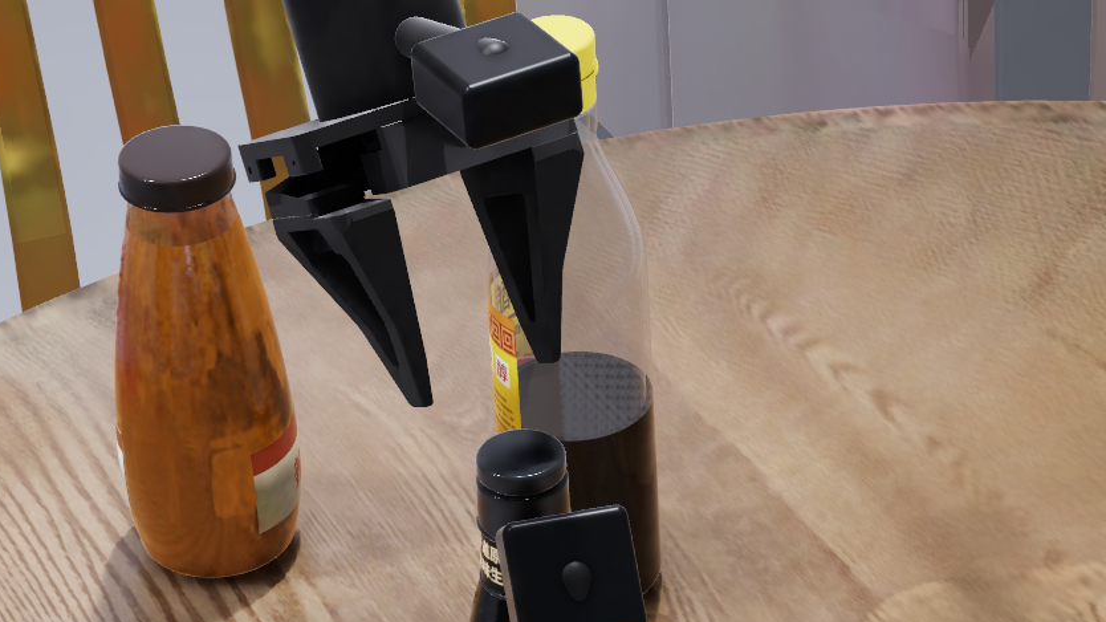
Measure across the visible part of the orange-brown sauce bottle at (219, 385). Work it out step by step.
Real size ≈ 7.1 cm
Edge pixels: (115, 396), (287, 378)
Size in the image = √((287 − 115)² + (396 − 378)²) = 173 px
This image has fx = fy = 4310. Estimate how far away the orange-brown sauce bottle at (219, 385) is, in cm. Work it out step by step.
Depth = focal length × real size ÷ size in the image = 4310 × 7.1 ÷ 173 = 176.9 cm
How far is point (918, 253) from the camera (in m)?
1.97
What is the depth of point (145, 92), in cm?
223.8
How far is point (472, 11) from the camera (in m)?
2.24
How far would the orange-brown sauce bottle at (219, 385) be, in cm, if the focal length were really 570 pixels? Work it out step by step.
Depth = focal length × real size ÷ size in the image = 570 × 7.1 ÷ 173 = 23.4 cm
